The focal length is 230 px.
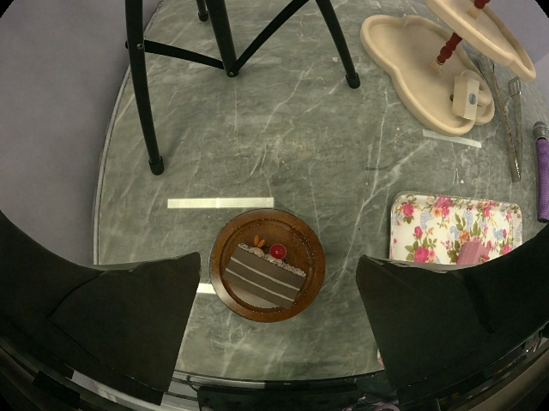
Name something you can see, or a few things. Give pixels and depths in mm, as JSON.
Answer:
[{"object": "brown striped cake slice", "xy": [256, 267], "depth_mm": 187}, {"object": "black music stand", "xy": [133, 43], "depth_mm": 114}, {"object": "white cake slice", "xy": [461, 101], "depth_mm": 235}]

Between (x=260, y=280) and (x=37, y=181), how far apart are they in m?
0.29

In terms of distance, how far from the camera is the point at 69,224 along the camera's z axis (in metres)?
0.23

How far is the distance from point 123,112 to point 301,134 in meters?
0.26

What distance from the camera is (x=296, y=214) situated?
0.818 ft

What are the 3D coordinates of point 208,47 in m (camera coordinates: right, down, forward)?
(-0.100, -0.241, 0.282)

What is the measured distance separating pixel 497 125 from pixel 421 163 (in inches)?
9.91

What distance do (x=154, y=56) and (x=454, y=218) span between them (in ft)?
1.68

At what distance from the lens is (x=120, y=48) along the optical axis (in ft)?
0.94

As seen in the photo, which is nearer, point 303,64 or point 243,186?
point 243,186

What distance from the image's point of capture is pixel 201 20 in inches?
11.29

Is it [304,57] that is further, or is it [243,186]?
[304,57]

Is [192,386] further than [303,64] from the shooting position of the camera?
No

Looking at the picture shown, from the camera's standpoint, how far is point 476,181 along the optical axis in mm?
254

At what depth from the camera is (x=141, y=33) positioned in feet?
0.37

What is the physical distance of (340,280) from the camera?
9.44 inches

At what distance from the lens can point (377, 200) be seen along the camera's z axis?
25.1 centimetres

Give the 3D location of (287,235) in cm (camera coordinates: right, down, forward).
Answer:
(1.3, 2.8, 21.5)
